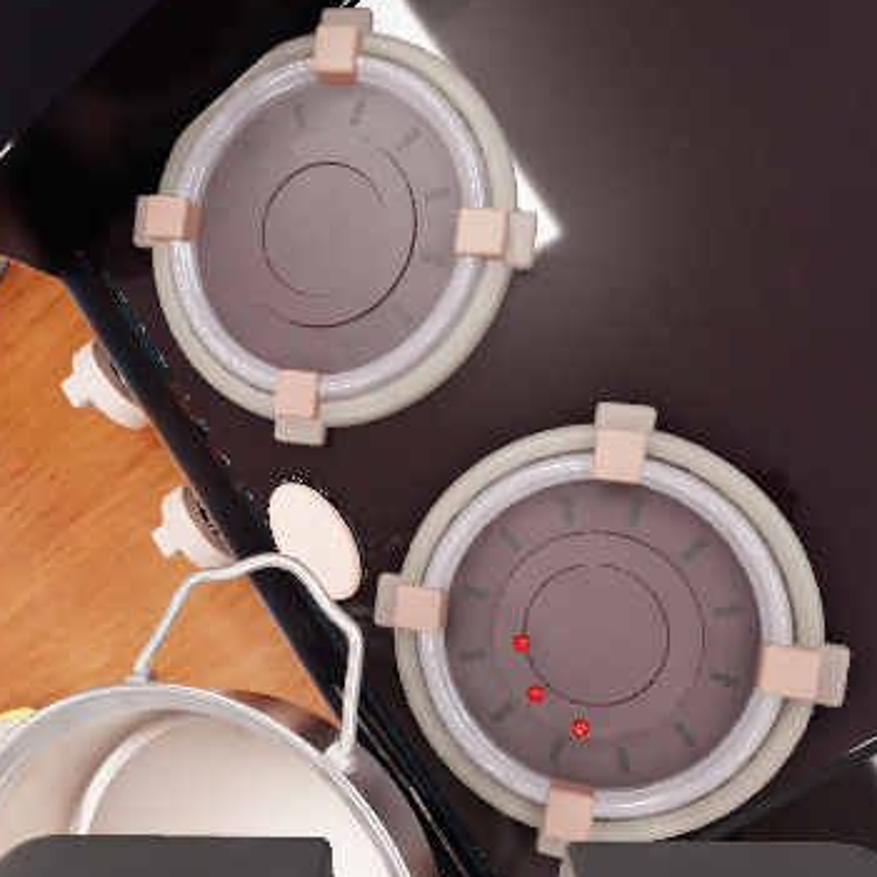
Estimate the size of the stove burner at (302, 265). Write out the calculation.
Physical size ~ 8.7 cm
Edges: (197, 371), (476, 92)
Size in pixels = sqrt((476 - 197)**2 + (371 - 92)**2) = 395 px
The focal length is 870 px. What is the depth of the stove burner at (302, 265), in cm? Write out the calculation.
Distance = focal length * physical size / size in pixels = 870 * 8.7 / 395 = 19.2 cm
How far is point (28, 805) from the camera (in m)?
0.17
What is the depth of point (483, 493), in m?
0.19
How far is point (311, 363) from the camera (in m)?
0.20
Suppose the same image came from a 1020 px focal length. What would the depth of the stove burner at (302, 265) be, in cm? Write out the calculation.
Distance = focal length * physical size / size in pixels = 1020 * 8.7 / 395 = 22.5 cm
